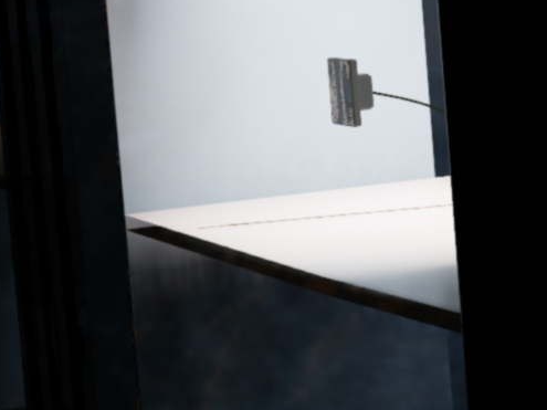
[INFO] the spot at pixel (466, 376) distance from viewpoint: 3.33 m
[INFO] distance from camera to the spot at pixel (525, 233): 3.11 m
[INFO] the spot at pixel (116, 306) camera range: 5.01 m
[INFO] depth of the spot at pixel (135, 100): 4.68 m
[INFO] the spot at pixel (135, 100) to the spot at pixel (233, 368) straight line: 0.49 m
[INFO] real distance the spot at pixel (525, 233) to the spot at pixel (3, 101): 2.51 m
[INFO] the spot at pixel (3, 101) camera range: 5.48 m
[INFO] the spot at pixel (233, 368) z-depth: 4.77 m
